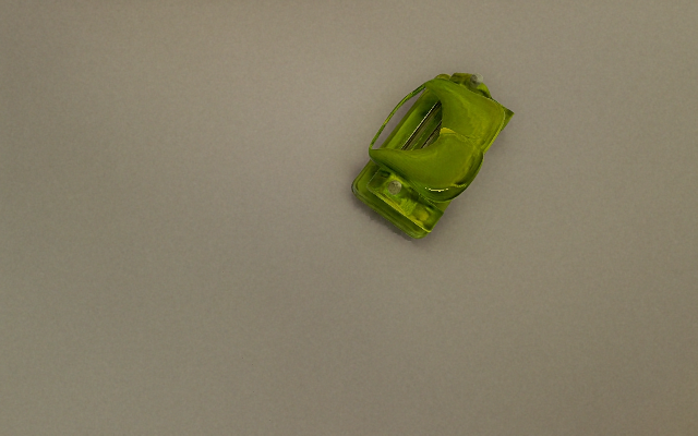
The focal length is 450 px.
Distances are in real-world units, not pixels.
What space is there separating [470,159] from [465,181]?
0.040ft

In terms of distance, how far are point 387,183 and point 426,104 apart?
67mm

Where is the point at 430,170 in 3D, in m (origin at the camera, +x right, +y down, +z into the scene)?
(0.043, -0.025, 0.242)

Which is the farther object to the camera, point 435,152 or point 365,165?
point 365,165

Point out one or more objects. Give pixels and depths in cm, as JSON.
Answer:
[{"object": "green hole punch", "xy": [404, 195], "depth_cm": 24.9}]

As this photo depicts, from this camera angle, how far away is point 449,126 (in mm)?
251

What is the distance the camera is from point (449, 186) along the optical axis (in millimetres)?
236

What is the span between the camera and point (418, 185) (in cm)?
24.4

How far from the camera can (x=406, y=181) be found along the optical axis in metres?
0.248

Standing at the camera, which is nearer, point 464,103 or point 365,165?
point 464,103

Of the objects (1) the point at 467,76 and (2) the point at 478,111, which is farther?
(1) the point at 467,76

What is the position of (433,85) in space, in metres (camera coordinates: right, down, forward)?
(0.049, -0.077, 0.263)

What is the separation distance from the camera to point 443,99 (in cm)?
25.6

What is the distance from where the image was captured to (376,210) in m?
0.265

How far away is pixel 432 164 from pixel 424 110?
0.052 metres

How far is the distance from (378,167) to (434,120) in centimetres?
4.7

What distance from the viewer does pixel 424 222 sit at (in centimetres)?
25.3

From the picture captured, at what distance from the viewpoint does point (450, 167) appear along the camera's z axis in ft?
0.785
